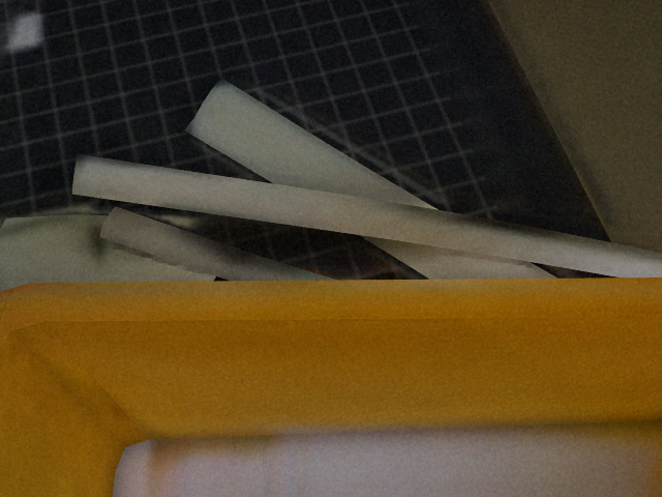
Relative to the camera, the long paper strip at x=410, y=226 sits at a depth of 22.6cm.
The camera is separated from the thin paper strip at x=253, y=269 by 22.4cm.
Of the point at x=141, y=139 and the point at x=152, y=342, the shallower in depth is the point at x=152, y=342.
